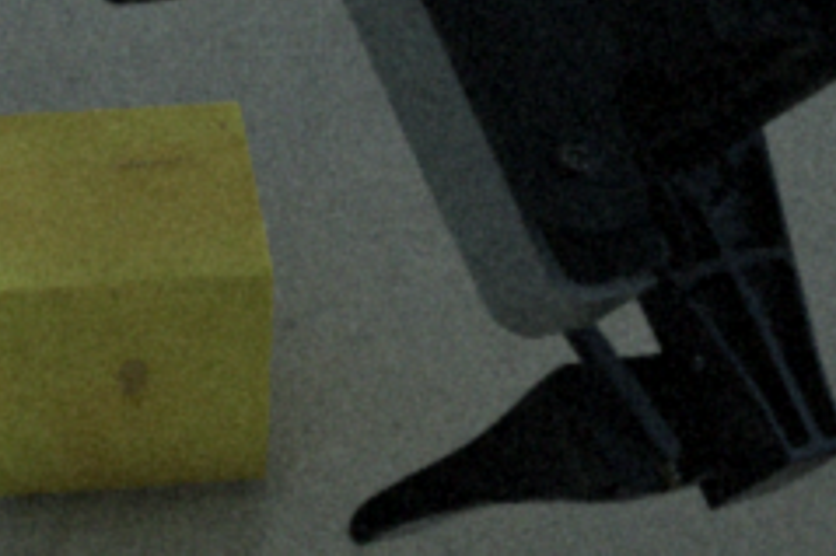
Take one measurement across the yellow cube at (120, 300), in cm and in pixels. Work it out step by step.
Actual size: about 8.3 cm
Opposite edges: (110, 108), (130, 485)
Size in pixels = sqrt((130 - 110)^2 + (485 - 108)^2) = 378 px
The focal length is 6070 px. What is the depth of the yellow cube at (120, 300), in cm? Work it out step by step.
Depth = focal length * actual size / size in pixels = 6070 * 8.3 / 378 = 133.3 cm
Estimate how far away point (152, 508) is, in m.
1.321
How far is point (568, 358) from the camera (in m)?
1.369
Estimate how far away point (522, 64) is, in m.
0.947
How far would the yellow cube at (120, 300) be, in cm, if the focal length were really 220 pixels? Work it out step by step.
Depth = focal length * actual size / size in pixels = 220 * 8.3 / 378 = 4.8 cm
